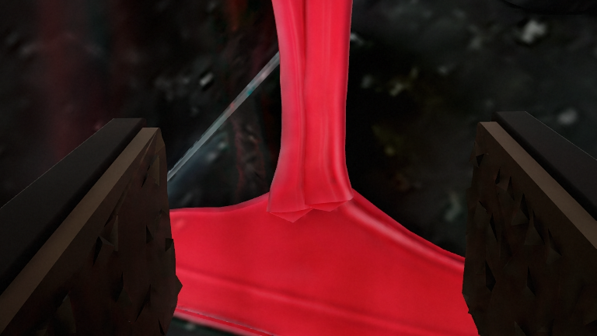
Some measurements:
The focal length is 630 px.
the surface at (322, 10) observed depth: 5.0 in
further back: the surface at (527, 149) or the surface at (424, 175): The surface at (424, 175)
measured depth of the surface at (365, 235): 5.8 in
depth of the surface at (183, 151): 7.6 in
